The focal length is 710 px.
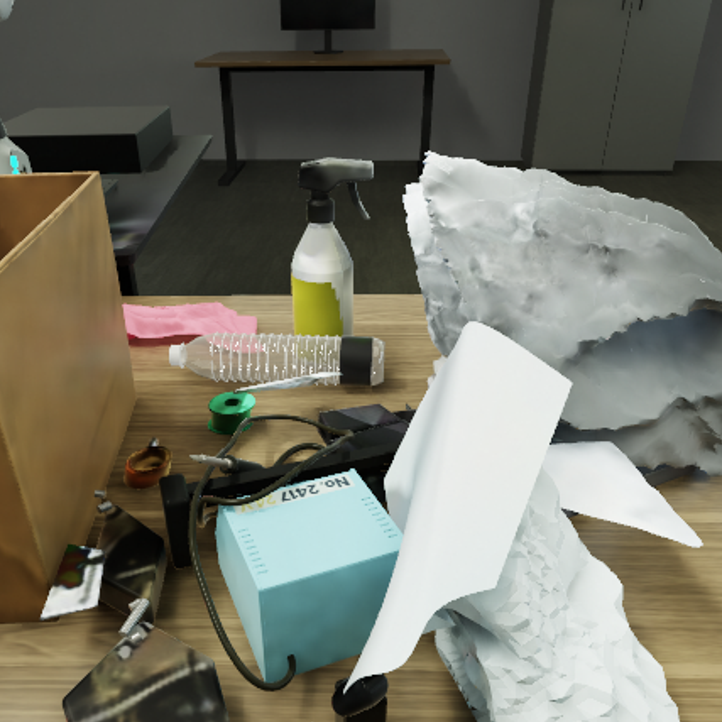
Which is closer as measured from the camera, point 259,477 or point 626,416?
point 259,477

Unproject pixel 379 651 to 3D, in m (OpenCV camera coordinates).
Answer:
(0.010, 0.152, 0.363)

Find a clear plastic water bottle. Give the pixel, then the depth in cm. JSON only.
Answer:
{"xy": [333, 357], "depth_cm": 84.6}

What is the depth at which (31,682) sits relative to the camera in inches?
18.89

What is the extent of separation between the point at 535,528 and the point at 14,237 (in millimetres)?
598

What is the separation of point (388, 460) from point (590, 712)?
0.900 feet

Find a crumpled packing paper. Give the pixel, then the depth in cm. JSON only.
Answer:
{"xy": [525, 692], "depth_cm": 41.6}

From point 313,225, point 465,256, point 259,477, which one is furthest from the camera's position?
point 313,225

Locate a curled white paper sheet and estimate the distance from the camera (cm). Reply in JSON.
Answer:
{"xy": [472, 506], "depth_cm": 43.5}

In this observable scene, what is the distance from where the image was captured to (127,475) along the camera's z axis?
0.68 metres

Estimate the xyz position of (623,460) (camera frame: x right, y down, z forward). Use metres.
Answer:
(0.211, 0.082, 0.586)

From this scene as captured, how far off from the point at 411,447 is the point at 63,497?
0.932 ft

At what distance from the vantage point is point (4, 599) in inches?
20.24

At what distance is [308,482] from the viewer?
0.55 meters

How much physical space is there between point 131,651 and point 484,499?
0.854 ft

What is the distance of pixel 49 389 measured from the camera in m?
0.54

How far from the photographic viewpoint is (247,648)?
20.20 inches

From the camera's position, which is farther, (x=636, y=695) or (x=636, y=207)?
(x=636, y=207)

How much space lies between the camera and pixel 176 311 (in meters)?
1.03

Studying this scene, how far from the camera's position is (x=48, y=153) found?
1.66 metres
